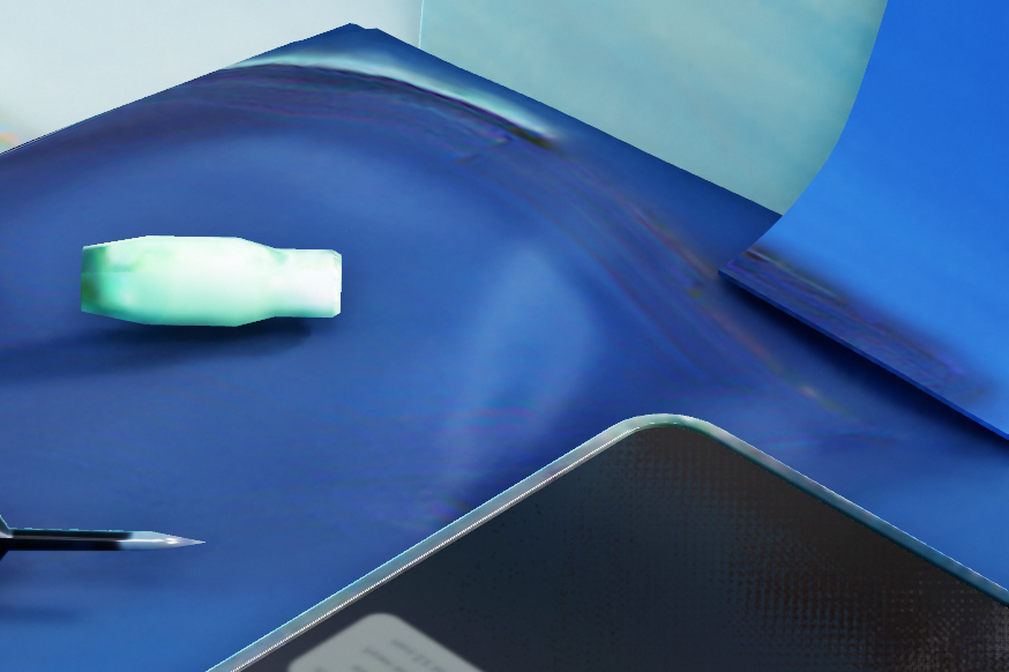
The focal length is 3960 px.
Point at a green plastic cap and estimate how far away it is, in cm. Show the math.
Position in the image: (275, 280)
Edge pixels: (80, 279), (340, 283)
Size in pixels = sqrt((340 - 80)^2 + (283 - 279)^2) = 260 px
Physical size: about 3.1 cm
Distance from the camera = focal length * physical size / size in pixels = 3960 * 3.1 / 260 = 47.2 cm
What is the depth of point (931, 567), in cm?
43.3
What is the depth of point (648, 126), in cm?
57.4
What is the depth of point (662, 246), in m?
0.51
